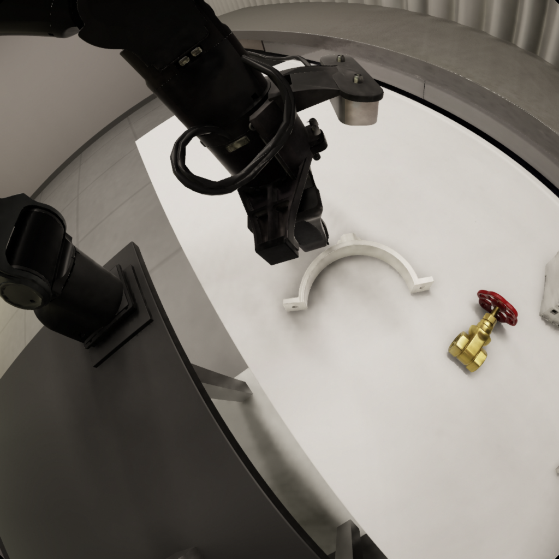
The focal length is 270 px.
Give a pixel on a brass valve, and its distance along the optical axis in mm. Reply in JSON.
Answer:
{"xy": [470, 358], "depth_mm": 190}

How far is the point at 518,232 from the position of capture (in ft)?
0.803

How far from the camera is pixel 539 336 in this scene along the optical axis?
0.190m

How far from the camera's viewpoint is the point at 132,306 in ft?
0.922

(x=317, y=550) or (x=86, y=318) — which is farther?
(x=86, y=318)

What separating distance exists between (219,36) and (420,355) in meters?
0.280

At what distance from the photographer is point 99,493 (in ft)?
0.656

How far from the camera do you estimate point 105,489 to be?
20.2 centimetres

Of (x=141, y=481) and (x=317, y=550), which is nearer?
(x=317, y=550)

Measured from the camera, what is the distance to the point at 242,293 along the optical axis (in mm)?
295

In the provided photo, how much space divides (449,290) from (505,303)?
6.9cm

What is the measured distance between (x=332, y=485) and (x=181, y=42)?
321 millimetres

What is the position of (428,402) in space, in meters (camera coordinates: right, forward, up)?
(0.134, 0.202, -0.111)

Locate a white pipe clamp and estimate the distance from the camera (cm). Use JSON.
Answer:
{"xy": [363, 247], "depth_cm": 26.7}

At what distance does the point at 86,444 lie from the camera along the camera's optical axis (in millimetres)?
232

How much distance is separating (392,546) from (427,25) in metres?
1.069

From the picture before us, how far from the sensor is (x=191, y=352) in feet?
3.565

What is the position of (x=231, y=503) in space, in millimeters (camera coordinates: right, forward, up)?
(-44, 185, -204)

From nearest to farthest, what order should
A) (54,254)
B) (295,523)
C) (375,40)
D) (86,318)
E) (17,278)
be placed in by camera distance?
(17,278) < (295,523) < (54,254) < (86,318) < (375,40)
